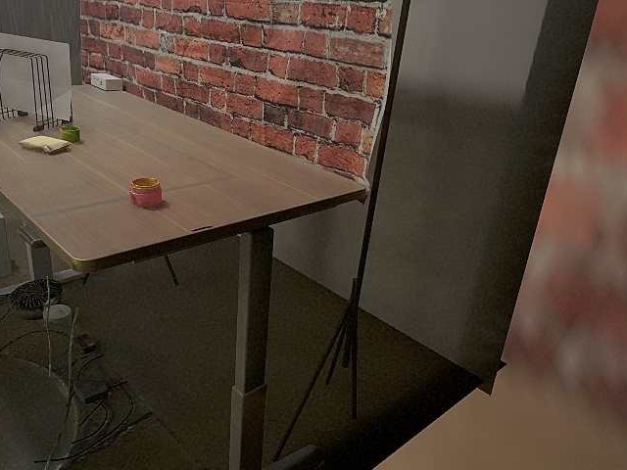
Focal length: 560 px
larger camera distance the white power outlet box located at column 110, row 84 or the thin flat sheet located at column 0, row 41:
The white power outlet box
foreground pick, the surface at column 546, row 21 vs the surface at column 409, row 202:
The surface at column 546, row 21
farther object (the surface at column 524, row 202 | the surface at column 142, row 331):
The surface at column 142, row 331
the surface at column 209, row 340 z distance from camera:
221 centimeters
